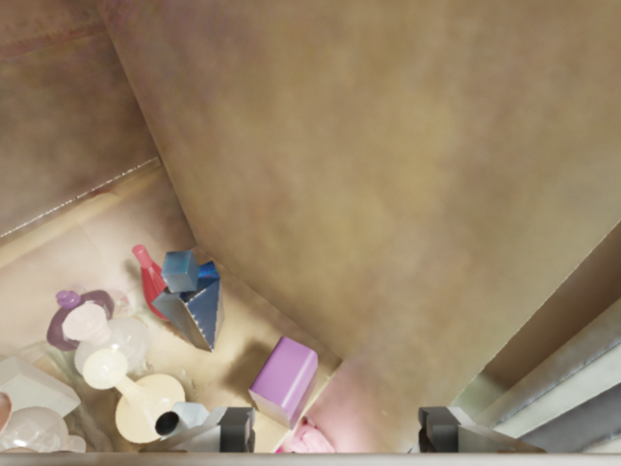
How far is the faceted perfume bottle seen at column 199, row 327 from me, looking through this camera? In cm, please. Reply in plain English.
Close to 40 cm.
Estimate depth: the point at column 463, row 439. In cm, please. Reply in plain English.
Its depth is about 11 cm.
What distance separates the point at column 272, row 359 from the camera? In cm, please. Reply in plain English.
About 36 cm from the camera.
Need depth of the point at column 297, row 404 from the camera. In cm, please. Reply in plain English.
36 cm.
